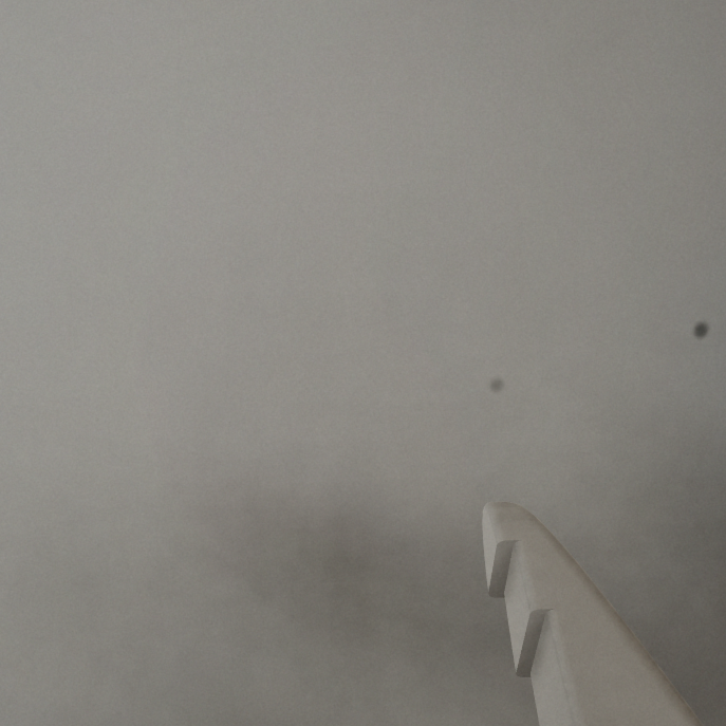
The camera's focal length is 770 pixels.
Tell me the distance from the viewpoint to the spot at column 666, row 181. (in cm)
18.6
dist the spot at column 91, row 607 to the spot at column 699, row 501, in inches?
6.3
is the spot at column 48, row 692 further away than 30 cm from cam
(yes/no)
no
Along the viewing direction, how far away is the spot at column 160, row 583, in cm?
18.1
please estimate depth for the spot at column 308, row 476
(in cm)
18.3
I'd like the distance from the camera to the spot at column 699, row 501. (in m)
0.210
